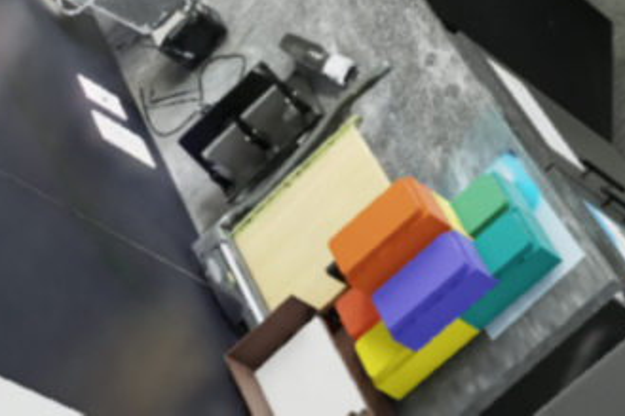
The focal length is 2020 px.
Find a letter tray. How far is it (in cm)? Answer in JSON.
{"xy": [284, 320], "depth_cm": 348.2}
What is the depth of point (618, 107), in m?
4.467
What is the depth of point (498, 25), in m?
4.061
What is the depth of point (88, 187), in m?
3.649
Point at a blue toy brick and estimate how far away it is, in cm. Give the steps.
Location: (441, 280)
Edge pixels: (387, 328), (476, 252)
Apparent size = √((476 − 387)² + (328 − 252)²) = 117 px
Physical size ≈ 19.1 cm
Distance from the camera = focal length × physical size / apparent size = 2020 × 19.1 / 117 = 329.8 cm
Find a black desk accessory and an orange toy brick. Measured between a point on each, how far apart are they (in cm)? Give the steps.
Black desk accessory: pixel (261, 145), depth ≈ 382.5 cm
Orange toy brick: pixel (403, 234), depth ≈ 328.5 cm
Offset in the image plane ≈ 23.9 cm
Depth offset = 382.5 − 328.5 = 54.0 cm
Straight-line distance = √(offset in the image plane² + depth offset²) = √(23.9² + 54.0²) = 59.1 cm
